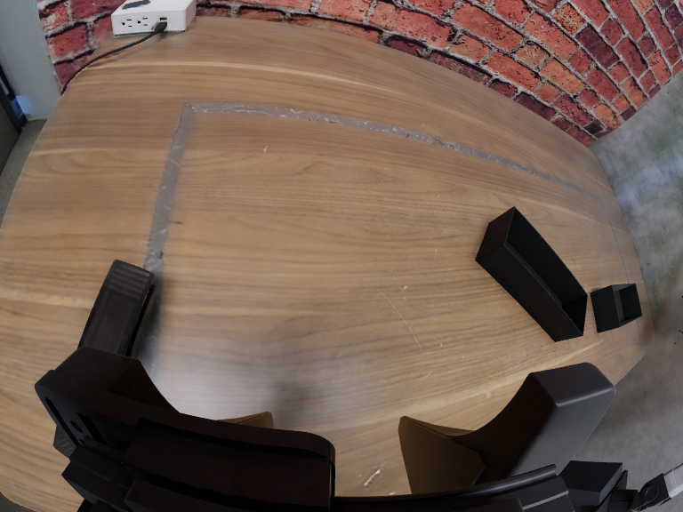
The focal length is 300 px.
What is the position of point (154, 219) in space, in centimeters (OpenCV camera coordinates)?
(-17.8, -3.5, 24.4)

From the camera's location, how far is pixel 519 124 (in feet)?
1.895

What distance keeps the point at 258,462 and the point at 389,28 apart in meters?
0.648

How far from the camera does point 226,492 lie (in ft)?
0.086

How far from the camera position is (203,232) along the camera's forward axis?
0.256 meters

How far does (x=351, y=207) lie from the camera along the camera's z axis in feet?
1.049

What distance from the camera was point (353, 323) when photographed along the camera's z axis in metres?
0.274

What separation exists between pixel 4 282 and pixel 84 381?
31.7cm

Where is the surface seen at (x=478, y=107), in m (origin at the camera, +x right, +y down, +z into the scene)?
(0.285, -0.311, 0.523)

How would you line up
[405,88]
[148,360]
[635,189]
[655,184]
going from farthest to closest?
[635,189], [655,184], [405,88], [148,360]

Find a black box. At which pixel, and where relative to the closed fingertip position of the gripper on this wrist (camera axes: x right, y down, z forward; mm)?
(506, 244), offset (242, -106, 245)

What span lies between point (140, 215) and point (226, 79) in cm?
22.4

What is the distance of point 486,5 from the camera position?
1.270ft

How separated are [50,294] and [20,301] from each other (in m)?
0.042

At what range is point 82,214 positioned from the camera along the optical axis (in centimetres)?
21.6

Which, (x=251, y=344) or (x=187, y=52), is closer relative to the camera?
(x=251, y=344)

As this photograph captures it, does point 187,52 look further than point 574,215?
No

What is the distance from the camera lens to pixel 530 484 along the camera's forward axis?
0.029 meters
